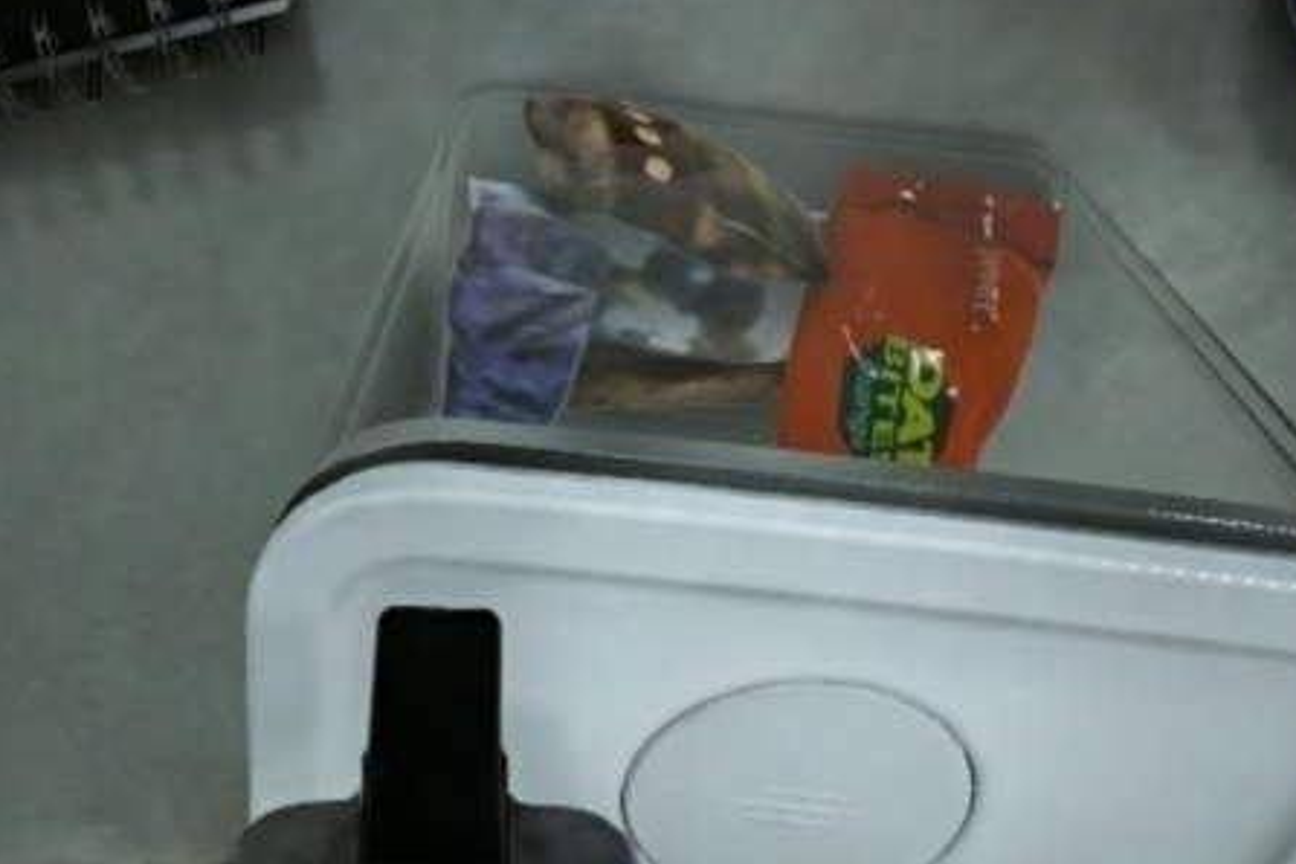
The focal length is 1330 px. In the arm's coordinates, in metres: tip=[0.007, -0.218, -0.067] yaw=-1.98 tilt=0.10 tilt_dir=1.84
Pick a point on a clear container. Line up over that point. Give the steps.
Clear container: at (613, 294)
Spot straight below the gripper: (451, 538)
Error right in the picture ≈ 0.020 m
Error up in the picture ≈ 0.003 m
Picture right, in the arm's axes = (cos(yaw), sin(yaw)) = (cos(-1.98), sin(-1.98)) = (-0.398, -0.917)
Picture up, in the arm's axes = (-sin(yaw), cos(yaw)) = (0.917, -0.398)
Move = error right × picture right + error up × picture up = 0.020 × (-0.398, -0.917) + 0.003 × (0.917, -0.398) = (-0.005, -0.020) m
Goal = tip + move = (0.007, -0.218) + (-0.005, -0.020) = (0.002, -0.238) m
Length of the move = √((-0.005)² + (-0.020)²) = 0.021 m
Lined up already (within 0.02 m)? 0.021 ≥ 0.02, so no
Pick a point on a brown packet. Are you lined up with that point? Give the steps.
Brown packet: at (604, 123)
Spot straight below the gripper: (451, 538)
Error right in the picture ≈ 0.020 m
Error up in the picture ≈ 0.000 m
Picture right, in the arm's axes = (cos(yaw), sin(yaw)) = (cos(-1.98), sin(-1.98)) = (-0.398, -0.917)
Picture up, in the arm's axes = (-sin(yaw), cos(yaw)) = (0.917, -0.398)
Move = error right × picture right + error up × picture up = 0.020 × (-0.398, -0.917) + 0.000 × (0.917, -0.398) = (-0.008, -0.018) m
Goal = tip + move = (0.007, -0.218) + (-0.008, -0.018) = (-0.001, -0.236) m
Length of the move = √((-0.008)² + (-0.018)²) = 0.01970 m
Lined up (within 0.02 m)? 0.01970 < 0.02, so yes
